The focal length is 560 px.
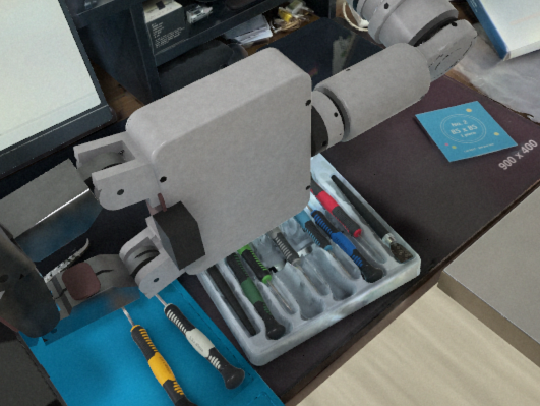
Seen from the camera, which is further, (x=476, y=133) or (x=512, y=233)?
(x=476, y=133)

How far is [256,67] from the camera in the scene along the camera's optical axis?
38.0cm

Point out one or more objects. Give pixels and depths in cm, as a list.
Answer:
- red screwdriver [335, 206]: 57.3 cm
- blue card [478, 136]: 65.7 cm
- white tool tray [337, 290]: 52.3 cm
- dark desk mat [392, 185]: 61.4 cm

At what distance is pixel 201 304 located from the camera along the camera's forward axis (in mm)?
523

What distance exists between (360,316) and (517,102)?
37.7 centimetres

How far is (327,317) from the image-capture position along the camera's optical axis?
19.40 inches

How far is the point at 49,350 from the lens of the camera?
49.5 cm

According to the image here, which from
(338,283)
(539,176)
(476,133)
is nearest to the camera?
(338,283)

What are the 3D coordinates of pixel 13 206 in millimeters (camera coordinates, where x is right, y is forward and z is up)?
(-155, 335, -2)

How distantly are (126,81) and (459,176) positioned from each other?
440mm

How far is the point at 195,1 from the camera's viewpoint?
745 mm

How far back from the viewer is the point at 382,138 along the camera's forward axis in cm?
66.5

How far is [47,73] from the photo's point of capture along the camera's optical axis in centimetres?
55.1

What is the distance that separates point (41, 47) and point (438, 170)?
0.44 m

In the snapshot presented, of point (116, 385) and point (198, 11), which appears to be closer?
point (116, 385)

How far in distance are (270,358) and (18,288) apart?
0.25 metres

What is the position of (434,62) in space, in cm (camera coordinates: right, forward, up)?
(14.2, 47.8, 12.1)

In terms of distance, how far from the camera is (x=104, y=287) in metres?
0.41
